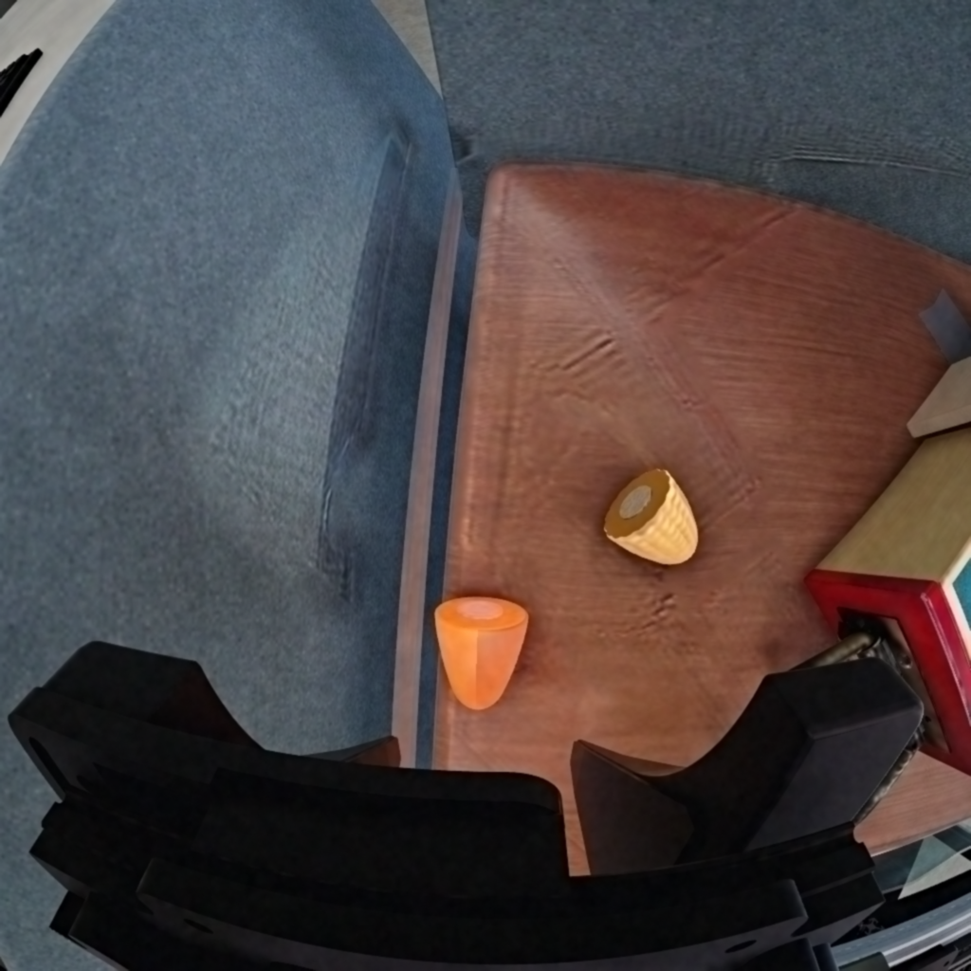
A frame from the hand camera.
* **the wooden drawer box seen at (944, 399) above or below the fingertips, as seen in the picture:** above
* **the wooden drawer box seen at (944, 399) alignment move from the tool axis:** 9.3 inches to the right, 4.3 inches up
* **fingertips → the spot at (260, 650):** 4.6 inches
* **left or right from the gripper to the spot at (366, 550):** left
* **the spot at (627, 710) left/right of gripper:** right
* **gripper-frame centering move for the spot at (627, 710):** 2.4 inches to the right, 1.3 inches down
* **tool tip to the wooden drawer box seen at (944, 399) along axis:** 3.3 inches
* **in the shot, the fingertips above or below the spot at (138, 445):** below
